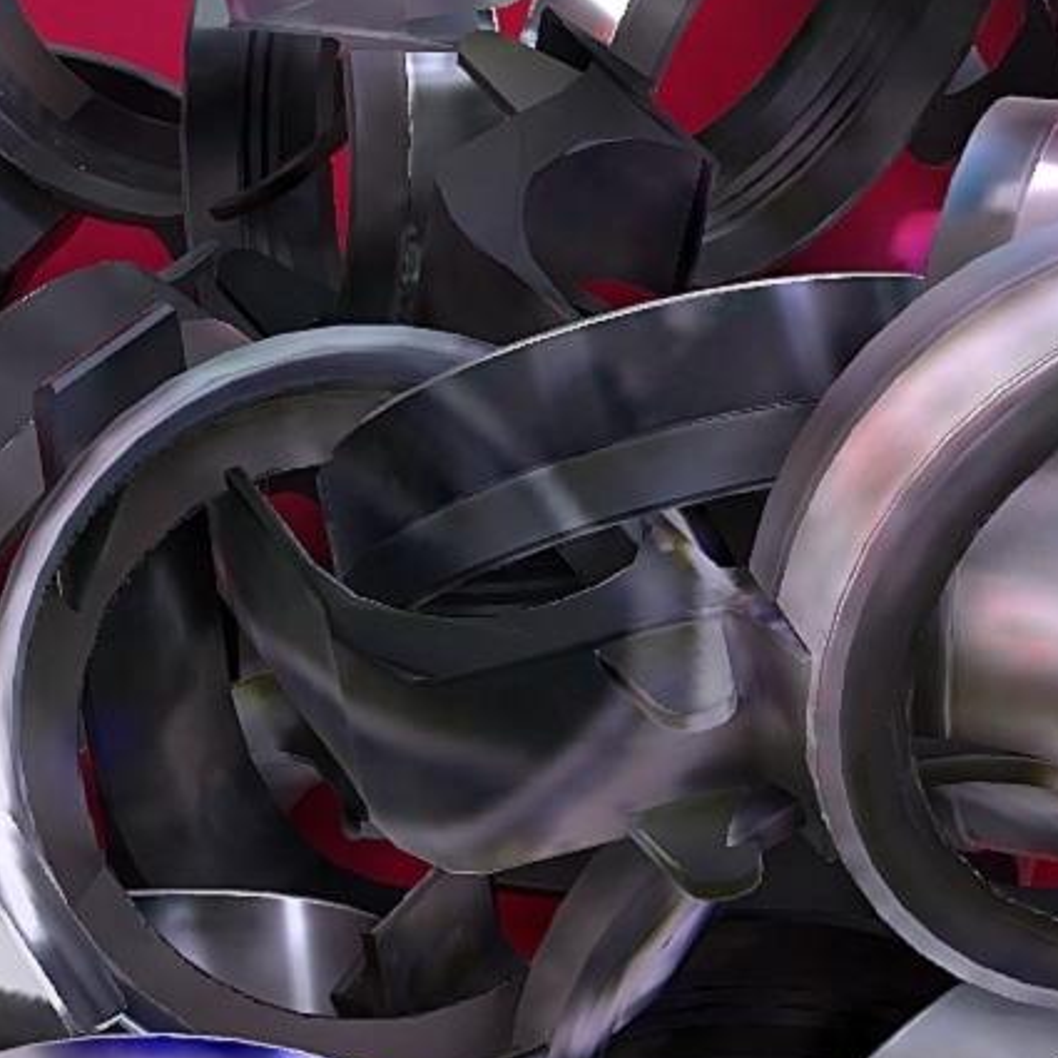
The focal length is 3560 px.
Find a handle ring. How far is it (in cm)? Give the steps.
Location: (815, 678)
Endpoints: (847, 366), (1038, 1005)
Apparent size = √((1038 − 847)² + (1005 − 366)²) = 667 px
True size ≈ 6.1 cm
Depth = focal length × true size ÷ apparent size = 3560 × 6.1 ÷ 667 = 32.6 cm
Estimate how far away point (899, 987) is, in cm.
36.9
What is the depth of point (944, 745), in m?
0.316
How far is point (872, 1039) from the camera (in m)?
0.374
